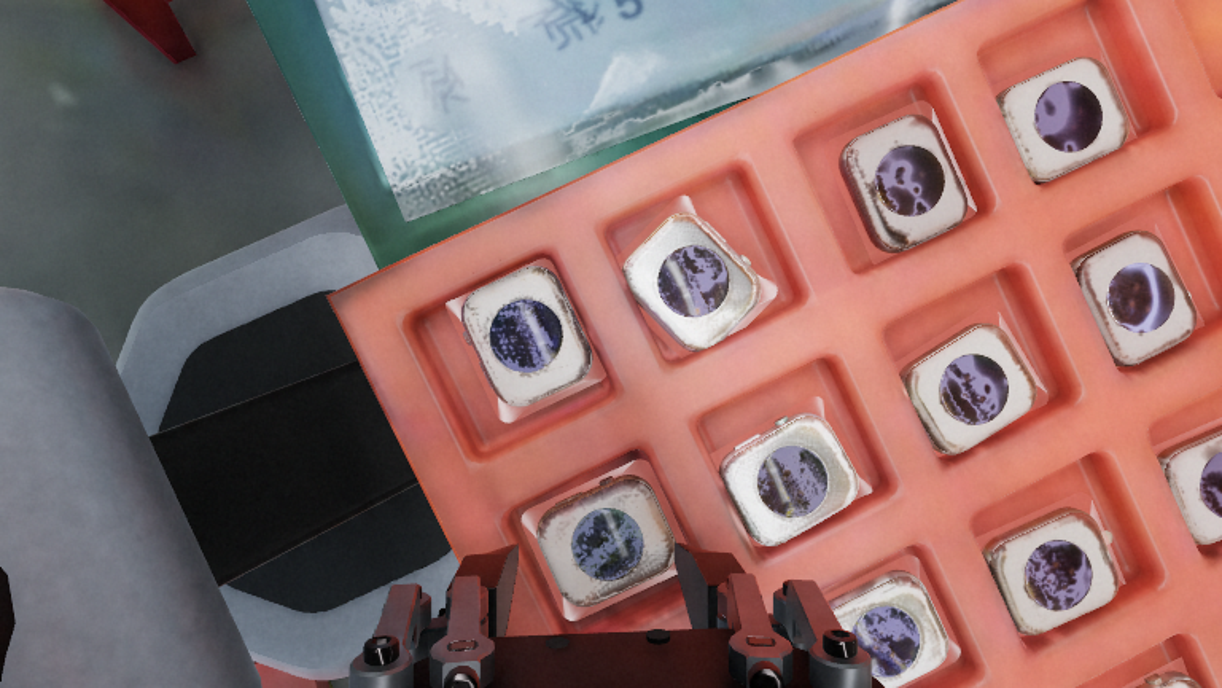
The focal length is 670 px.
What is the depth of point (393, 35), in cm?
25.7
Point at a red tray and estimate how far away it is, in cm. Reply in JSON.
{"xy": [796, 203], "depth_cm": 23.8}
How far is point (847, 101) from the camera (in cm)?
23.9
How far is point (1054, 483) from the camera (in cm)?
25.6
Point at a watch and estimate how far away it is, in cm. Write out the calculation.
Position in the image: (506, 327)
Endpoints: (496, 278), (554, 402)
Apparent size = sqrt((554 - 496)**2 + (402 - 278)**2) = 137 px
Physical size ~ 4.9 cm
Distance = focal length * physical size / apparent size = 670 * 4.9 / 137 = 24.0 cm
